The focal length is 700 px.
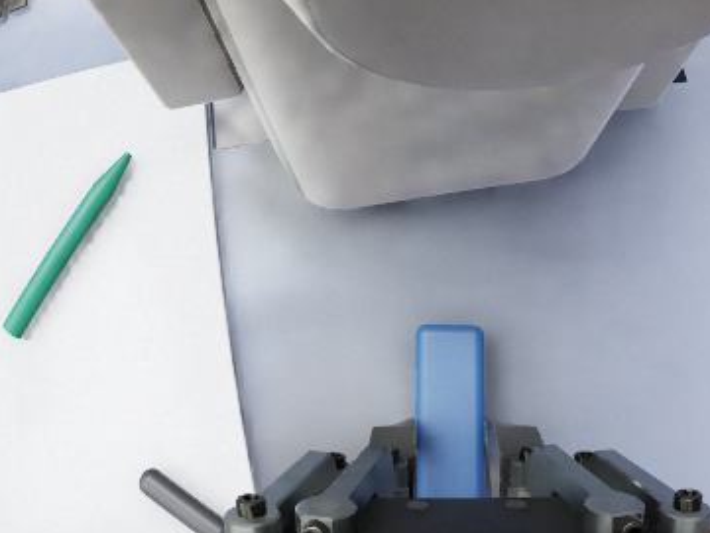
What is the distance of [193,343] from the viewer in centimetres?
24.1

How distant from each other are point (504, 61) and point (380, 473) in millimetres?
91

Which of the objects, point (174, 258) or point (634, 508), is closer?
point (634, 508)

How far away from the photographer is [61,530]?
0.232 meters

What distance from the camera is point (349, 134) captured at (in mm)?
176

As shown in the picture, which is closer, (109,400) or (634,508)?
(634,508)

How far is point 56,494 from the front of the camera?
0.235 metres

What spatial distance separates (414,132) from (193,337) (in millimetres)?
112

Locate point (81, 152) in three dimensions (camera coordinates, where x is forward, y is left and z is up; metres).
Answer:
(0.262, 0.109, 0.045)

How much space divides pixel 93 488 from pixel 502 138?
0.604ft

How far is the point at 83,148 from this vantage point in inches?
10.34

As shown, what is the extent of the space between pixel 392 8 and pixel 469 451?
0.169 meters

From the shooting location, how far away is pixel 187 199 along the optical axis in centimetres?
25.3

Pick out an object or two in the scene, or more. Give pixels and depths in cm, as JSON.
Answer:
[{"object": "green pen", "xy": [34, 288], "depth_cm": 24.3}, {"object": "dark grey rod", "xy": [183, 502], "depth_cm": 22.1}]

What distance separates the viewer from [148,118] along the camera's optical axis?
26.2 cm

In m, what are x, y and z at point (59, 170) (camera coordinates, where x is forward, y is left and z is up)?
(0.262, 0.118, 0.039)

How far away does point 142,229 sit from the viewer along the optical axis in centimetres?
25.3
